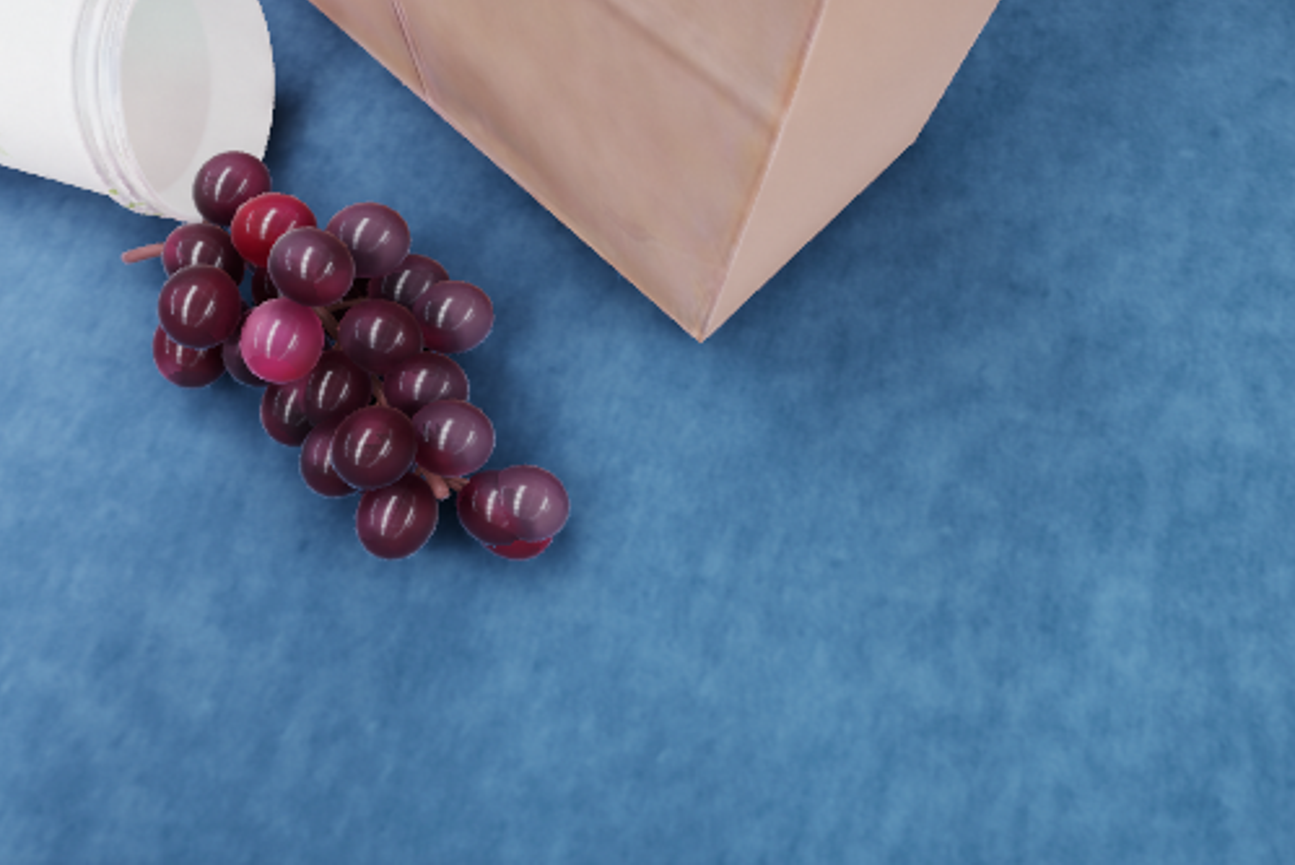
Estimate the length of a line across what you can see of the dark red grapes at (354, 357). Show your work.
Actual size ≈ 13.0 cm
Edges: (197, 223), (557, 532)
Apparent size = sqrt((557 - 197)^2 + (532 - 223)^2) = 474 px
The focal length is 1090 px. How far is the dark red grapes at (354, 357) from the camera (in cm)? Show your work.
Depth = focal length * actual size / apparent size = 1090 * 13.0 / 474 = 29.9 cm
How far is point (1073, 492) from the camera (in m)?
0.328
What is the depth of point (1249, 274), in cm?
36.3
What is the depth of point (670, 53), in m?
0.248
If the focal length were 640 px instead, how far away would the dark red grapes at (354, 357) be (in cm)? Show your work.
Depth = focal length * actual size / apparent size = 640 * 13.0 / 474 = 17.6 cm
